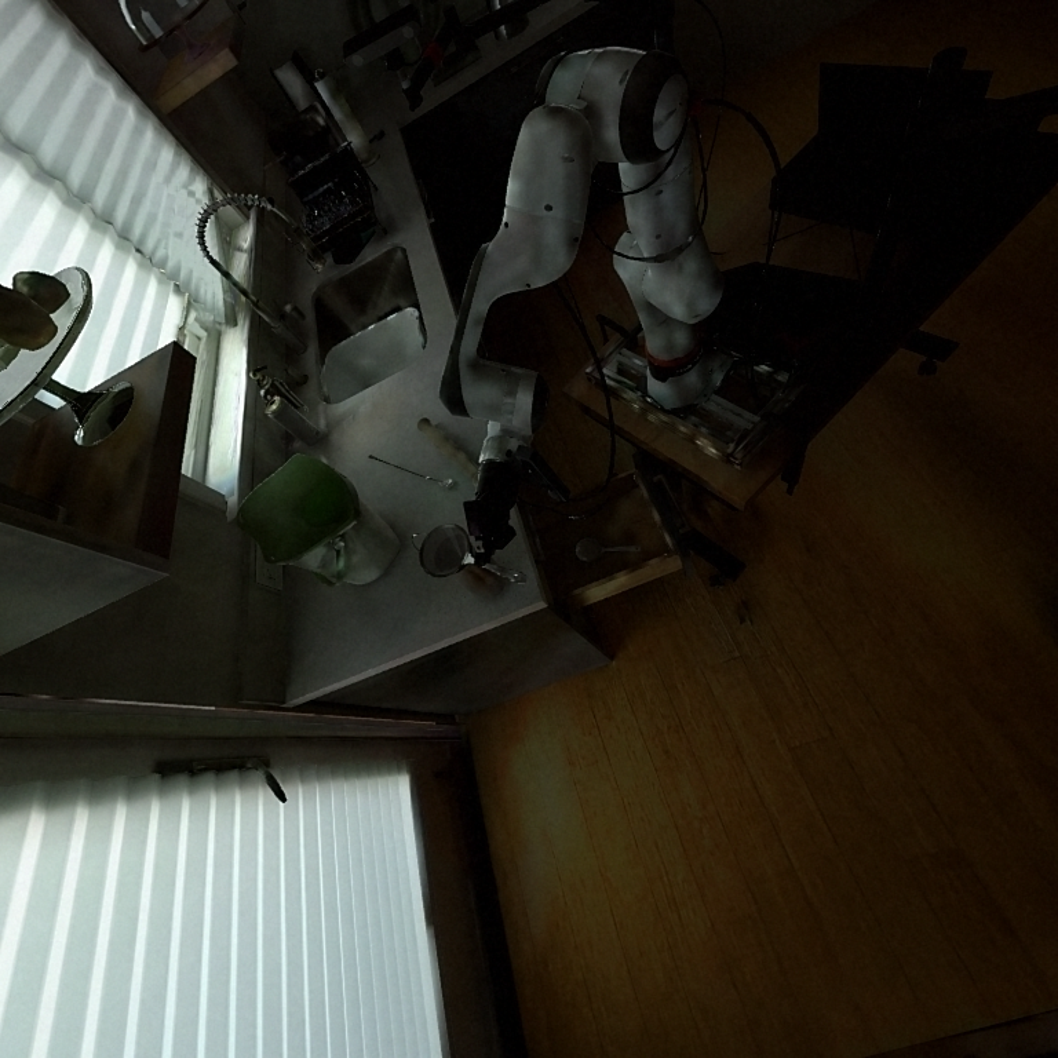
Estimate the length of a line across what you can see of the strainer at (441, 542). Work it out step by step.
True size ~ 8.7 cm
Edges: (435, 527), (453, 572)
Size in pixels = sqrt((453 - 435)**2 + (572 - 527)**2) = 48 px
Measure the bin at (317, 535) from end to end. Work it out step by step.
True size ~ 29.9 cm
Edges: (270, 476), (361, 583)
Size in pixels = sqrt((361 - 270)**2 + (583 - 476)**2) = 140 px
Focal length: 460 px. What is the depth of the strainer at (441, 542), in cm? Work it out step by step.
Distance = focal length * true size / size in pixels = 460 * 8.7 / 48 = 83.4 cm
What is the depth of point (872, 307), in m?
0.864
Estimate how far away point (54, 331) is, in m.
0.549
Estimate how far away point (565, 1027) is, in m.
1.325
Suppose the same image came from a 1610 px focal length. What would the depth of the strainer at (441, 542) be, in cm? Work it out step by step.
Distance = focal length * true size / size in pixels = 1610 * 8.7 / 48 = 291.8 cm
